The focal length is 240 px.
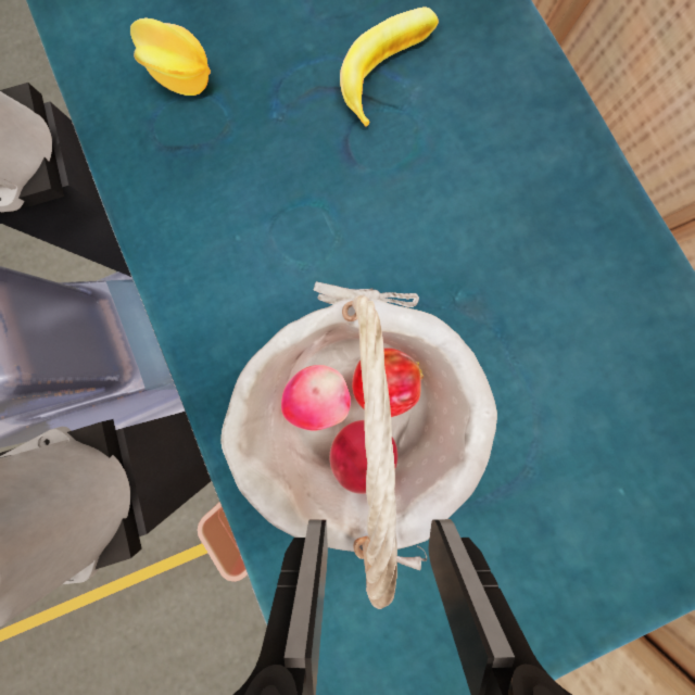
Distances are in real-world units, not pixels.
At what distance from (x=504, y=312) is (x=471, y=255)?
0.293 feet

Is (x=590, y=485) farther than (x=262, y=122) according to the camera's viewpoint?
No

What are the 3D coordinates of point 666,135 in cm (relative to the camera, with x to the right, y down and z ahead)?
(58.8, -39.2, 44.2)

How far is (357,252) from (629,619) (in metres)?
0.571

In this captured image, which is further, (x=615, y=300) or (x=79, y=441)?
(x=615, y=300)

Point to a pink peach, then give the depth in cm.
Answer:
(327,407), 24.3 cm

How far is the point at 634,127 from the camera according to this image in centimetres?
47.0

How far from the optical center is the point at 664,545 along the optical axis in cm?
29.9

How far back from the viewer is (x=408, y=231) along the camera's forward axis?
1.098 ft

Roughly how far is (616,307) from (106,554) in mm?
725

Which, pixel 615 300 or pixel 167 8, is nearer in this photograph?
pixel 615 300

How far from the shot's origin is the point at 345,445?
232 mm

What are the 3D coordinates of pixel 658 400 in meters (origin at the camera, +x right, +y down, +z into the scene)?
(0.407, 0.069, 0.313)

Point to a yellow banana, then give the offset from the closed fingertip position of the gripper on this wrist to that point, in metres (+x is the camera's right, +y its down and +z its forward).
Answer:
(397, 29), offset (0.057, -0.514, 0.237)

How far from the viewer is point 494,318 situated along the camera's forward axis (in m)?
0.324

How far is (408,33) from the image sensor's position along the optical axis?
1.099 ft

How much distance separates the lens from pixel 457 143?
1.131ft

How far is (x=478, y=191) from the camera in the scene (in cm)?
33.9

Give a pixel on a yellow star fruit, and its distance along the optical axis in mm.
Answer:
[181, 76], 321 mm

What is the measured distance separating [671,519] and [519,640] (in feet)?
1.492
